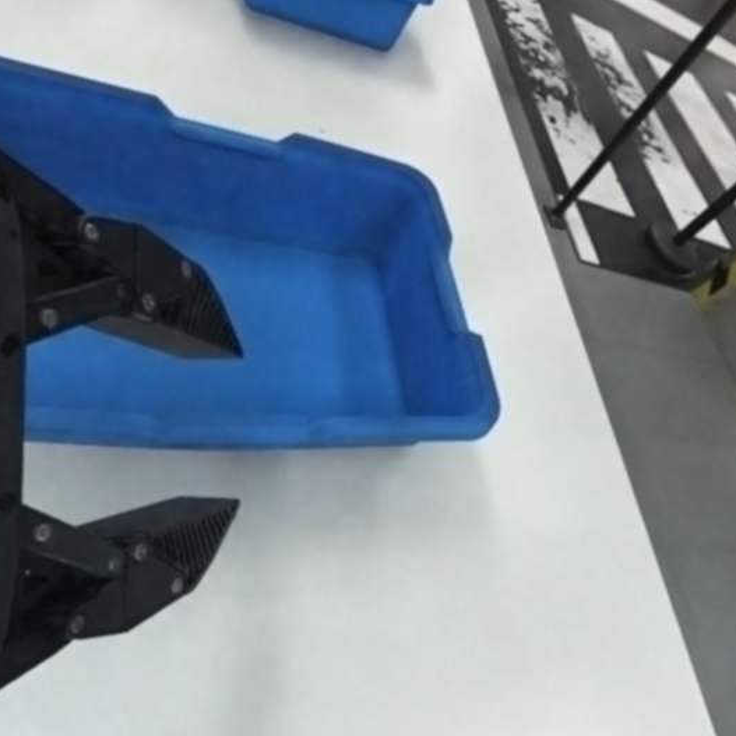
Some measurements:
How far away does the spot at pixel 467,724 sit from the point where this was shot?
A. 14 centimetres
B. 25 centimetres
B.
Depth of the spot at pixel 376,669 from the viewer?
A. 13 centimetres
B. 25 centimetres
B.
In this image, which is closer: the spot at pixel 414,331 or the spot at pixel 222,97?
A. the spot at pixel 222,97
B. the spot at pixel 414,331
B.
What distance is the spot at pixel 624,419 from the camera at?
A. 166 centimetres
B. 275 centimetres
A.
